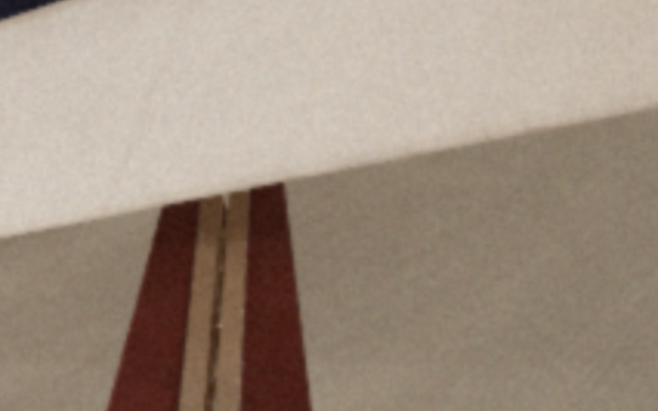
### Please tell me the depth of the spot at (594, 353) as seen from the camera. In centimetres, please. Answer in a sentence.
The distance between the lens and the spot at (594, 353) is 53.5 centimetres.

### How much more depth does the spot at (446, 227) have than the spot at (44, 282), in centimetres? Answer in a sentence.
The difference in camera distance, the spot at (446, 227) minus the spot at (44, 282), is 16.2 centimetres.

### Estimate the distance between the camera and the spot at (264, 397). In centimetres, please. Answer in a sentence.
The spot at (264, 397) appears at a camera distance of 10.4 centimetres.

